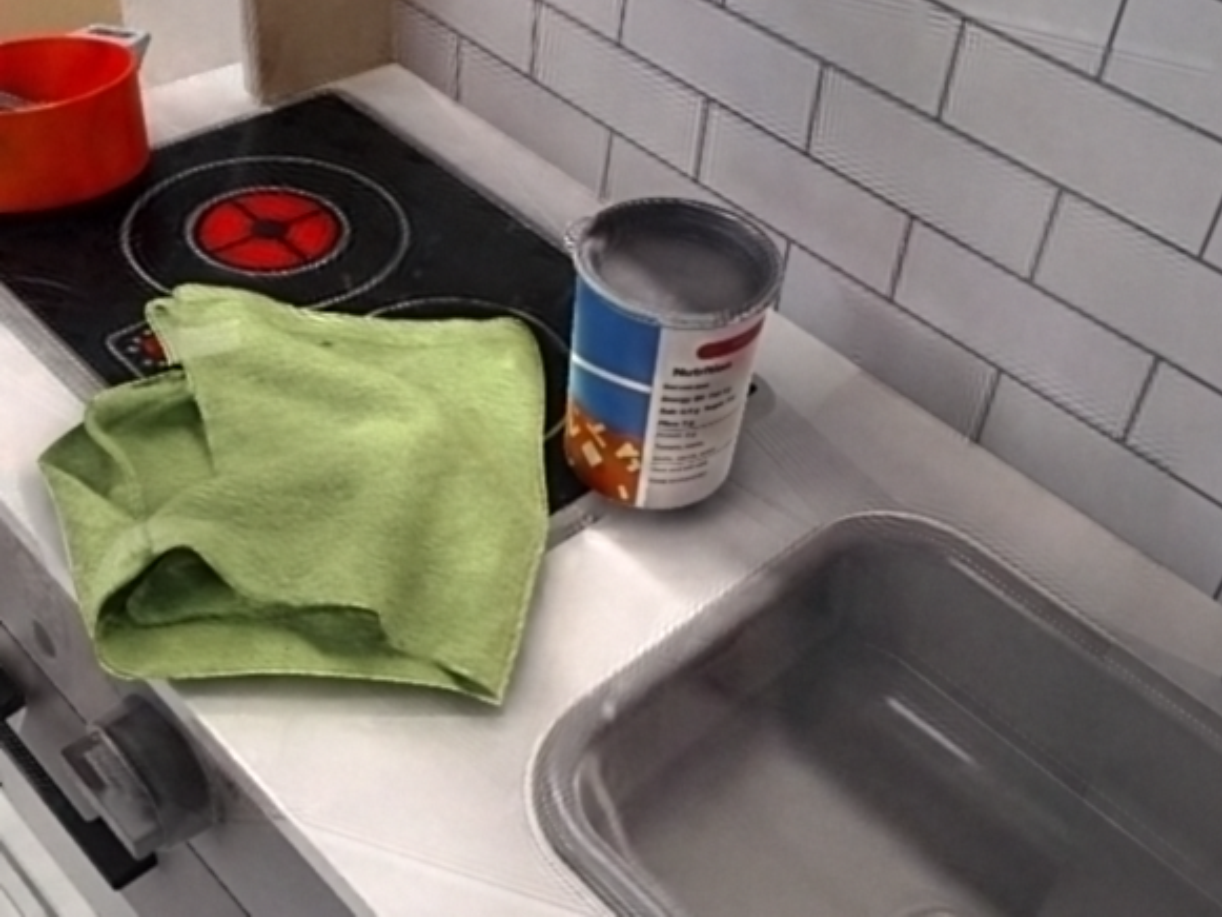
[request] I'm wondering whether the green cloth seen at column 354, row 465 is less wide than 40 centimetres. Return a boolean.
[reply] true
